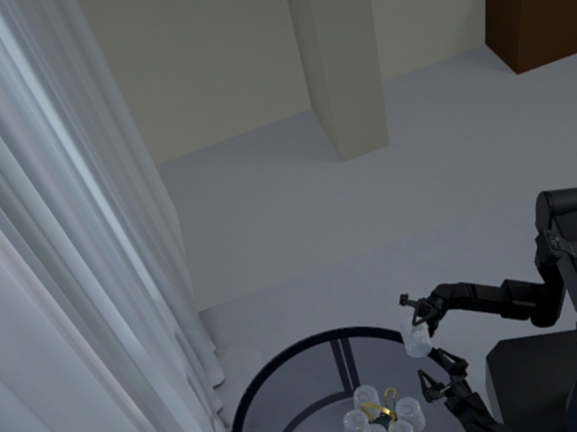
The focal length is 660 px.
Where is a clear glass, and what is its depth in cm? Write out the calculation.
Position in the image: (417, 334)
Edge pixels: (410, 317), (422, 356)
Span in pixels = √((422 - 410)² + (356 - 317)²) = 41 px
Real span ≈ 11.7 cm
Depth = focal length · real span / span in pixels = 660 · 11.7 / 41 = 188.3 cm
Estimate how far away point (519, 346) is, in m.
2.347
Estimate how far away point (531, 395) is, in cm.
221.7
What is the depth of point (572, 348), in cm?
228.9
